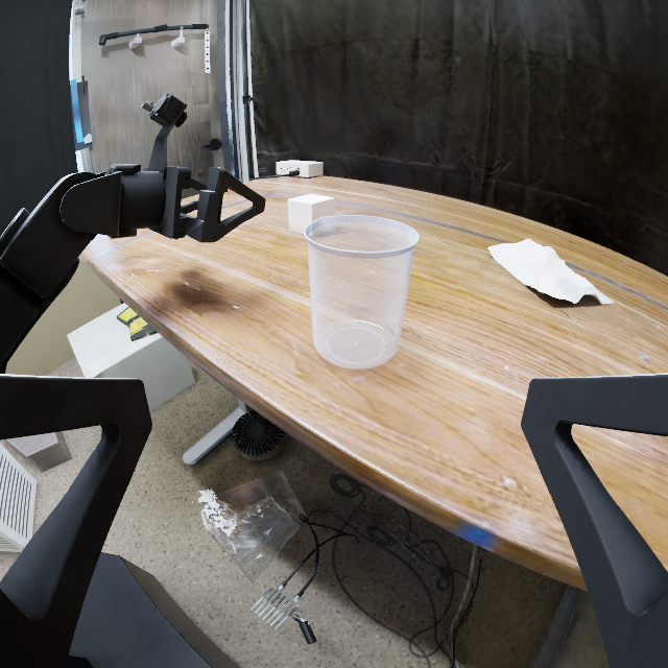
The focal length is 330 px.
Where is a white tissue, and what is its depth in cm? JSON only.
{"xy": [550, 275], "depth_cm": 35.5}
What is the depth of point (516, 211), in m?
0.67
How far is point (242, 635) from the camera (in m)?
0.61
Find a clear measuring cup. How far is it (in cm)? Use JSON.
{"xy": [370, 269], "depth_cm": 18.5}
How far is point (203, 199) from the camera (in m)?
0.25
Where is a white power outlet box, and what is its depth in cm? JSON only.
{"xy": [294, 171], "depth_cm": 89.0}
